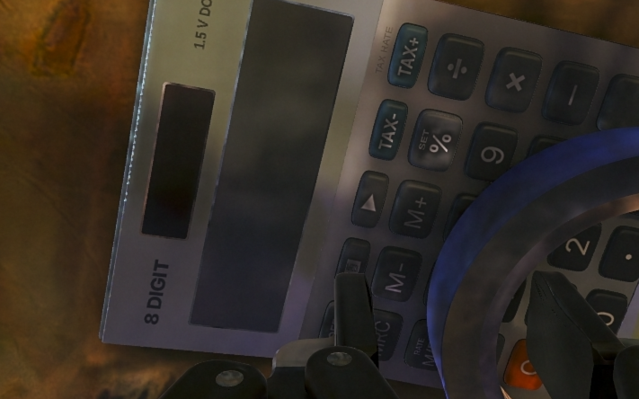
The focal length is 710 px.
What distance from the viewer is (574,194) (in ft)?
0.49

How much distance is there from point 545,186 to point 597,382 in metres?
0.04

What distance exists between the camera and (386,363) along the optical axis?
7.50 inches

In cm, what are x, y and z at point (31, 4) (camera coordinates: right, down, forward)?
(-6.7, -4.5, 16.4)

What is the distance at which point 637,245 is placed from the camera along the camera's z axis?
0.587 ft

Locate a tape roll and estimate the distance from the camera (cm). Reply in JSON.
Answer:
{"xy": [485, 256], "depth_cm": 15.3}

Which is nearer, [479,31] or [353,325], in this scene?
[353,325]

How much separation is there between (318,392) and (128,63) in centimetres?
10.4

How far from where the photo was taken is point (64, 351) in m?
0.19

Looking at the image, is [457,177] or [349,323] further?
[457,177]

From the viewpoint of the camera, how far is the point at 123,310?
0.17m

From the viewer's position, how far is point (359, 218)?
0.575 ft

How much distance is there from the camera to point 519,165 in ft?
0.55

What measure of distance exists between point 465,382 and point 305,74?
0.259 feet

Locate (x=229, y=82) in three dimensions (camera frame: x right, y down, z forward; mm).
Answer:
(-20, -26, 160)

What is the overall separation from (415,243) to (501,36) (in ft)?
0.18

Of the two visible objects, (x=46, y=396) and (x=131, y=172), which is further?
(x=46, y=396)

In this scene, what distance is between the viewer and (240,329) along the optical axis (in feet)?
0.60
